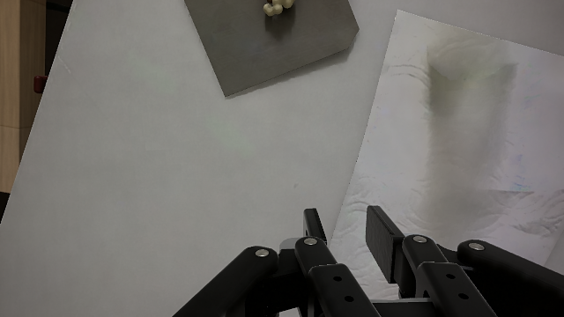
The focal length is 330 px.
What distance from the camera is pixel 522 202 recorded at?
24.3cm

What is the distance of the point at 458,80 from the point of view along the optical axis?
0.23 meters

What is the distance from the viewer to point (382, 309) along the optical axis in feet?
0.30

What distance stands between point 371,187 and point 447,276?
0.15 m

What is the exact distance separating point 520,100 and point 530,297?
17.8cm

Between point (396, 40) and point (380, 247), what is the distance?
0.15 meters

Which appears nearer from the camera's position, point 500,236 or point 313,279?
point 313,279

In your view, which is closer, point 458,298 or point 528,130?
point 458,298

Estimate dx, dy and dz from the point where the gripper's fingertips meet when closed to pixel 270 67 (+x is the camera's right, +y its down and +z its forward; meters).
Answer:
(-0.038, -0.099, 0.062)

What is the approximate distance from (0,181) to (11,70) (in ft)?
0.31

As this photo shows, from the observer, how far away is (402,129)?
236 mm

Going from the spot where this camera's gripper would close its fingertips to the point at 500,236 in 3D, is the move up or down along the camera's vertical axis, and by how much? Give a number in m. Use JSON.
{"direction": "down", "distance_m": 0.025}

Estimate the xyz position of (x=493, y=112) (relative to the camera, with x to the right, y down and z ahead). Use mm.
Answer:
(150, -33, 232)

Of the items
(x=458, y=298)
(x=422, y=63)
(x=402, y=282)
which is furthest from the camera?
(x=422, y=63)

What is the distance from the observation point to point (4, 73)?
255 mm

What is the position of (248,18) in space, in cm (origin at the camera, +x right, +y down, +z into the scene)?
(-2.3, -9.7, 22.7)

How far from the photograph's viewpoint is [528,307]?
0.10 m

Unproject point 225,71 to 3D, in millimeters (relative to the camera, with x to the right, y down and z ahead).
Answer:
(-41, -62, 235)

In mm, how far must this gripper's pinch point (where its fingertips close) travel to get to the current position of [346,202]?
81

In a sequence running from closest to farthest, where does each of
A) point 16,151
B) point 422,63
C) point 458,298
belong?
point 458,298 → point 422,63 → point 16,151

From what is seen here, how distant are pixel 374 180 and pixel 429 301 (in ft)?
0.50

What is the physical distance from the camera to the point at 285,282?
11.5cm

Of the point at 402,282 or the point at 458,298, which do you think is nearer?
the point at 458,298

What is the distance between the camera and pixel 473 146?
236 mm

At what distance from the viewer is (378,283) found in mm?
250

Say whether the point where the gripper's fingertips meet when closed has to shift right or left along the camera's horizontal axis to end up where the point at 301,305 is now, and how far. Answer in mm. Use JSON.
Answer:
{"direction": "left", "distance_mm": 23}

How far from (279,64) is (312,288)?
17.0 cm
